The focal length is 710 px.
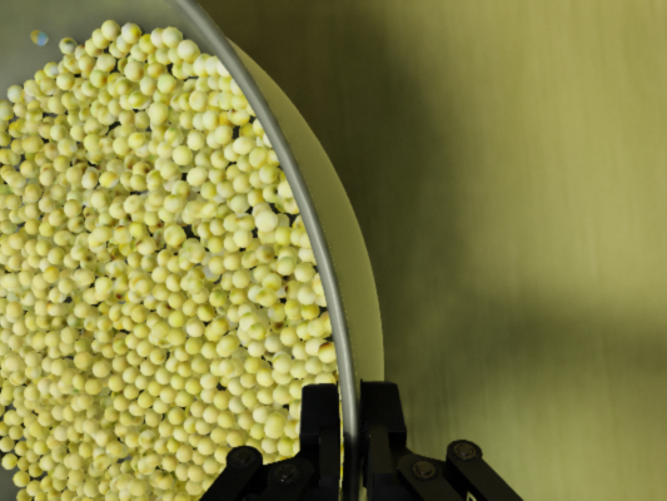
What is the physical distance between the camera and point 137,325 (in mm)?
279

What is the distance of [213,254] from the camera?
0.859 ft

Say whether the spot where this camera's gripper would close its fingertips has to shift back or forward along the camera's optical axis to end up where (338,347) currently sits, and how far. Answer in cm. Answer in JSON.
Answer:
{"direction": "back", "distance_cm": 2.5}

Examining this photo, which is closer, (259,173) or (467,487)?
(467,487)

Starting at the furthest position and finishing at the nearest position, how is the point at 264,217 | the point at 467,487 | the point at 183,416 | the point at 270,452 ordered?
the point at 183,416
the point at 270,452
the point at 264,217
the point at 467,487

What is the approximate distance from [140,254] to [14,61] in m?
0.094

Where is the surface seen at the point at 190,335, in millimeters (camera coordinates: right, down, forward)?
(-52, 31, 262)

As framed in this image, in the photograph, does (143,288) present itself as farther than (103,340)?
No

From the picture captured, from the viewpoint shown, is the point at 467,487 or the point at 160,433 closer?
the point at 467,487

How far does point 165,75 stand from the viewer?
0.251 m

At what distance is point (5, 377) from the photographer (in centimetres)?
32.7

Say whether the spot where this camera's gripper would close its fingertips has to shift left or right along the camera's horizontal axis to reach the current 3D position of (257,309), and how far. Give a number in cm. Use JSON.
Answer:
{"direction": "left", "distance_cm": 3.1}

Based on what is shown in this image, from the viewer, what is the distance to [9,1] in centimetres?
25.5

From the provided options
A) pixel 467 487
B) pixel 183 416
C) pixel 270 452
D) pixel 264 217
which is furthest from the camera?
pixel 183 416

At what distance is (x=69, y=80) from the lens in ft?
0.903

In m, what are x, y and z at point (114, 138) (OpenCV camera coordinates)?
(-0.086, -0.044, 0.280)

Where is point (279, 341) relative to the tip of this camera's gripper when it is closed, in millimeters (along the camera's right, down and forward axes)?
(-22, -3, 72)

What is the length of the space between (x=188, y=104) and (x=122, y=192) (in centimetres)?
5.3

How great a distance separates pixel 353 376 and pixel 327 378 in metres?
0.084

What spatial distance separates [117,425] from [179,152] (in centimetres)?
11.8

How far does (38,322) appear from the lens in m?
0.300

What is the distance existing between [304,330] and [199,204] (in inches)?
2.33

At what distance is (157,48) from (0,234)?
13.3cm

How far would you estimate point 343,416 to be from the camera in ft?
0.505

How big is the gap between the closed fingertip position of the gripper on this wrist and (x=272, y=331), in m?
0.082

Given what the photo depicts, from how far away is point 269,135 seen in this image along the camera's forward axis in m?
0.154

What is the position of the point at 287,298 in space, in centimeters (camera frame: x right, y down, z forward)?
(-1.6, 1.7, 25.0)
